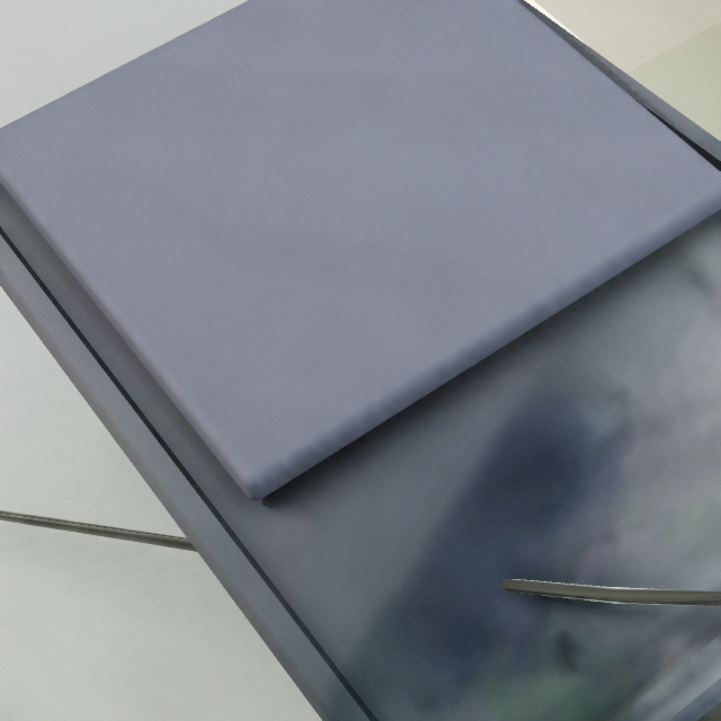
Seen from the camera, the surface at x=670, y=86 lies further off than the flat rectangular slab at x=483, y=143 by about 139 cm.
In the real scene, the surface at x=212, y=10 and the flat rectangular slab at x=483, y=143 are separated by 44 cm, point to point.
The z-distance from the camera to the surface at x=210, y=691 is 80 cm.
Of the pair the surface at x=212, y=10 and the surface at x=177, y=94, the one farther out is the surface at x=212, y=10.
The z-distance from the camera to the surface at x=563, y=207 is 69 cm.
